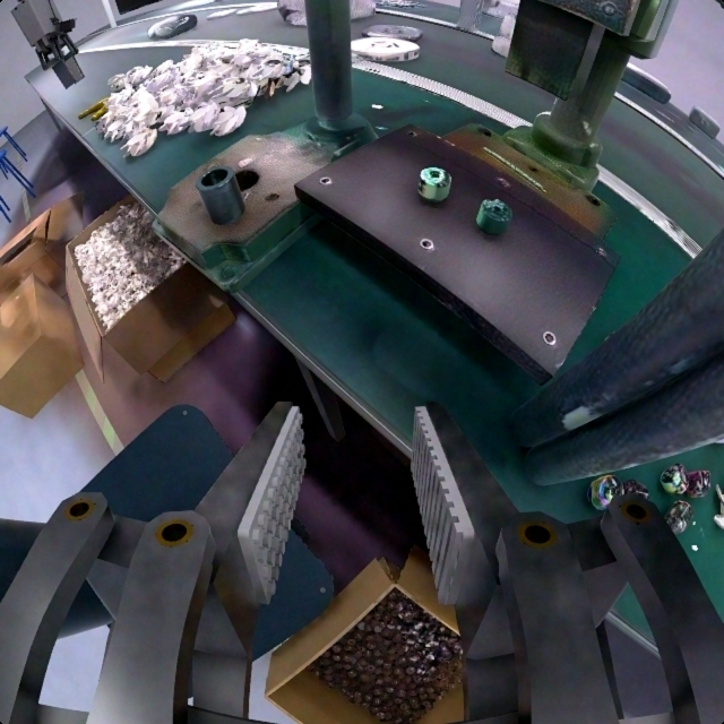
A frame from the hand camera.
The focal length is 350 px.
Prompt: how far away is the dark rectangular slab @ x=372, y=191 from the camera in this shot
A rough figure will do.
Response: Approximately 8 inches

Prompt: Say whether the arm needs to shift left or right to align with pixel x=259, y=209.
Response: Left

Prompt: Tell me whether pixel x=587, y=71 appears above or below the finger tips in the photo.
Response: Above

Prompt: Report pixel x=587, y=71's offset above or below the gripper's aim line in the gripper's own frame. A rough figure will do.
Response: Up 7 inches

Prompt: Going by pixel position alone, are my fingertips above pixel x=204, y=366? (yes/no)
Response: No

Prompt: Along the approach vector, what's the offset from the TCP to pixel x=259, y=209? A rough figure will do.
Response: Approximately 5 inches

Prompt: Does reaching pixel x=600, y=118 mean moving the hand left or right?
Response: Right

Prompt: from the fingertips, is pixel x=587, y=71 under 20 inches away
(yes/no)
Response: Yes

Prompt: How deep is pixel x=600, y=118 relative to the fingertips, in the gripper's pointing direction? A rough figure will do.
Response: Approximately 6 inches

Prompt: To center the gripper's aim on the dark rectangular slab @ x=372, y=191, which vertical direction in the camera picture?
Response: Up

